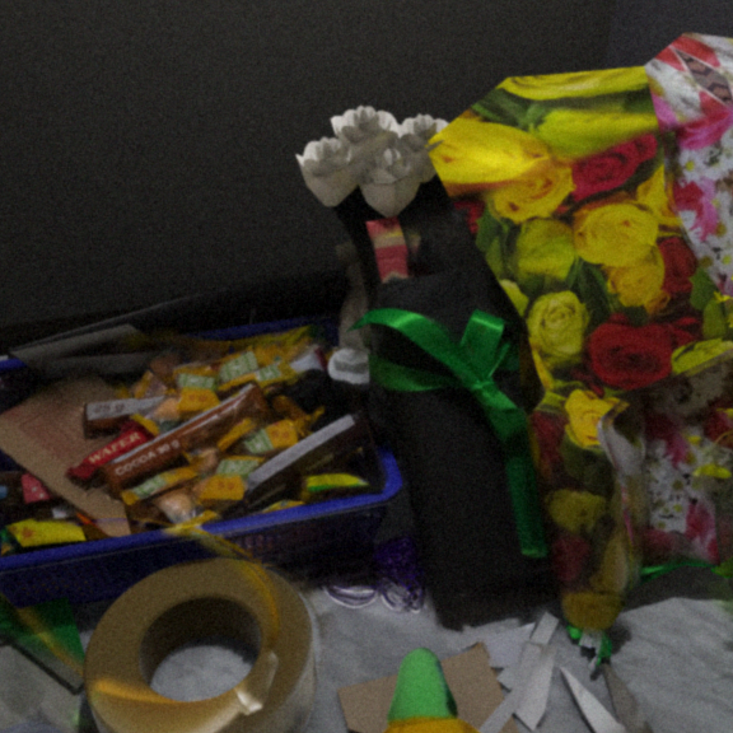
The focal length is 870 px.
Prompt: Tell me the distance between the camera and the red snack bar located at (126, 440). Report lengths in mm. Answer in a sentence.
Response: The red snack bar located at (126, 440) sits about 648 mm away.

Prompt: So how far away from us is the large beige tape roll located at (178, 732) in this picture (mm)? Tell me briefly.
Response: Its depth is about 516 mm.

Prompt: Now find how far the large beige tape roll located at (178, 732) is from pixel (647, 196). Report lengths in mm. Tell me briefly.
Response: Roughly 439 mm in a straight line.

